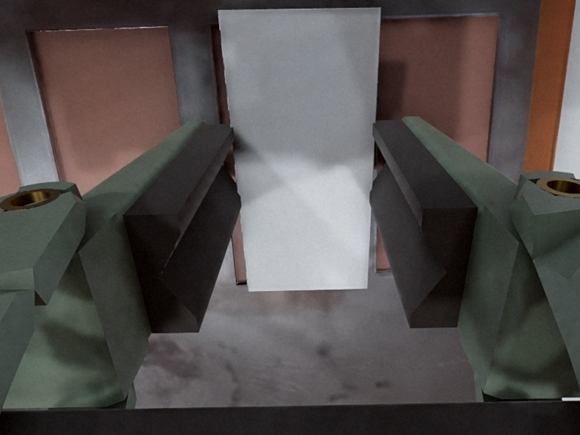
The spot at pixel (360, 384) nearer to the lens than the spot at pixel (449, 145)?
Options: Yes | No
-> No
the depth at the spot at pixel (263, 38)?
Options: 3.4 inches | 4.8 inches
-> 3.4 inches
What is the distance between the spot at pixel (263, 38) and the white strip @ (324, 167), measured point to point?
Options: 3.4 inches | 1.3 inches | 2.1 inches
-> 1.3 inches
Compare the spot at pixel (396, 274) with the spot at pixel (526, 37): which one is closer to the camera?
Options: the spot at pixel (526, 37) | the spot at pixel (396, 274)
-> the spot at pixel (396, 274)
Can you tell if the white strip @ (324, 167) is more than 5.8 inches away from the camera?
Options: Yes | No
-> No
